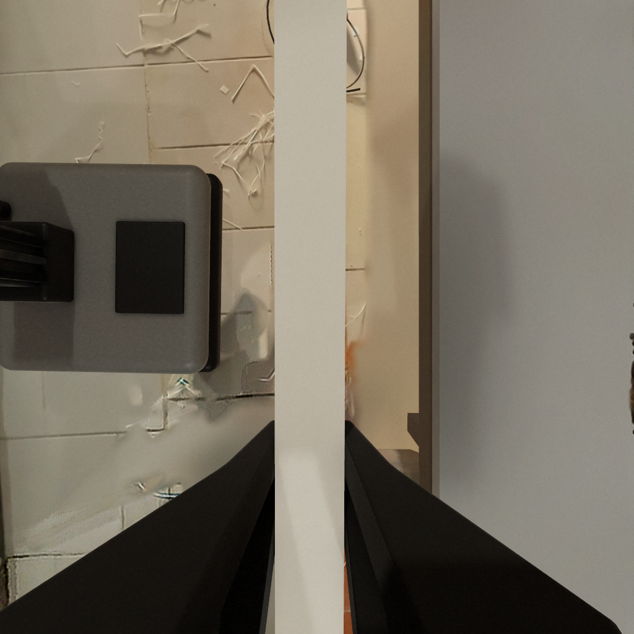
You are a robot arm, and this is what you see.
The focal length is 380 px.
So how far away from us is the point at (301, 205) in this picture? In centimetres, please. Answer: 8.7 cm
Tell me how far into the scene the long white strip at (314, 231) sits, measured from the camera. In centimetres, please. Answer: 8.7 cm
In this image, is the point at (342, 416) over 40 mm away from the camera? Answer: yes
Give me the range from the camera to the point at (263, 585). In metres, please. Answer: 0.081 m
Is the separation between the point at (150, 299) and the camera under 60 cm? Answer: no
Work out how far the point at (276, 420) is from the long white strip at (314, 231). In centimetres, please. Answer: 4.5 cm
